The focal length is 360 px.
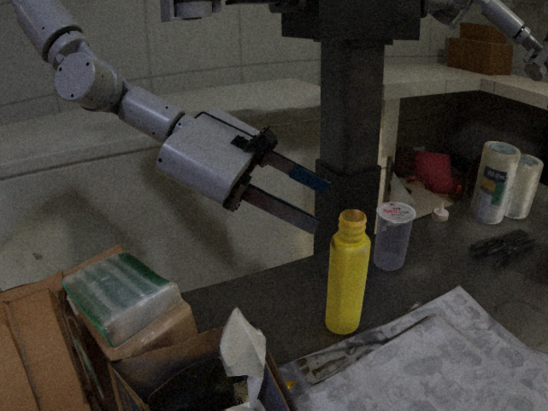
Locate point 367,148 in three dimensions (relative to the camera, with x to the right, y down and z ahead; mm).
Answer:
(238, -144, 892)

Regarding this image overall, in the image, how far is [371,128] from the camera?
0.870 meters

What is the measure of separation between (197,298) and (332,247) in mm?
282

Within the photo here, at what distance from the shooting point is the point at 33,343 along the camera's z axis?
14.83 inches

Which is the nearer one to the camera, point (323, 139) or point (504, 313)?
point (504, 313)

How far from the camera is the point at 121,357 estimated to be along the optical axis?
0.384m

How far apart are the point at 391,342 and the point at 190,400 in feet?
0.951

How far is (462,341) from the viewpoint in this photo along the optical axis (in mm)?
477

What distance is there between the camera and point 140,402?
0.403m

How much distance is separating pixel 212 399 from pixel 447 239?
59.1 centimetres

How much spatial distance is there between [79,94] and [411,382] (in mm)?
556

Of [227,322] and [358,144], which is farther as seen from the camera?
[358,144]

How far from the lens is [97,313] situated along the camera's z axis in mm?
396

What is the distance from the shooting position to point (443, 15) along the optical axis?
0.898 metres

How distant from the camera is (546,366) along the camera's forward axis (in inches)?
15.99

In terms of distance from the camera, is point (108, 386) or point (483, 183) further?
point (483, 183)

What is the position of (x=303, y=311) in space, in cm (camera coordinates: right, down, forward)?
(4.9, 17.8, 58.6)

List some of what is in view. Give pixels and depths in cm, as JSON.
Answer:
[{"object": "yellow squeeze bottle", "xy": [344, 267], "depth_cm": 46.5}, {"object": "green white package", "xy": [95, 290], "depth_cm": 42.8}, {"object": "sealed drink cup", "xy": [388, 219], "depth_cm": 61.1}]
